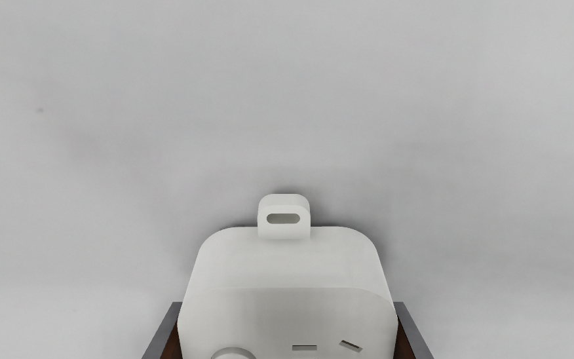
The point at x=189, y=273 or the point at x=211, y=110: which one is farther away from the camera?
point at x=189, y=273

Tell me if the point at x=257, y=39 is farther away than the point at x=568, y=236. Reply YES or NO.
NO

Estimate depth: the point at x=399, y=143. I need it in mm. Digits only.
138

Does the point at x=368, y=276 fall at a range of less than 90 millimetres from the camera? Reply YES or NO.
NO

What's the camera's distance to the point at x=460, y=6? I need it in mm. Digits only.
118

Straight-line distance, the point at x=189, y=273 to the point at x=568, y=236? I need it in mm. Digits only.
146

